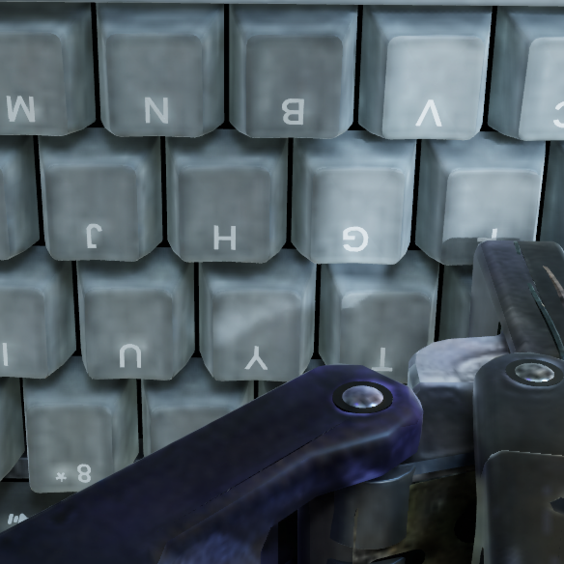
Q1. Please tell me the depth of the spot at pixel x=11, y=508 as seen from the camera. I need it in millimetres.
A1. 194 millimetres

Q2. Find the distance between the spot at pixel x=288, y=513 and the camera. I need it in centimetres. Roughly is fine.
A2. 11 centimetres

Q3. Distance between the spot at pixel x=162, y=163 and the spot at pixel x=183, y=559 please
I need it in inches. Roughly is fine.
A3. 4 inches

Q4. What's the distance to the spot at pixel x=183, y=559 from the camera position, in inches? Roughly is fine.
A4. 4 inches

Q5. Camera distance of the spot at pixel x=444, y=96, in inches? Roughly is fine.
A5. 6 inches

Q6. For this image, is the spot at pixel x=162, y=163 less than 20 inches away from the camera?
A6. yes

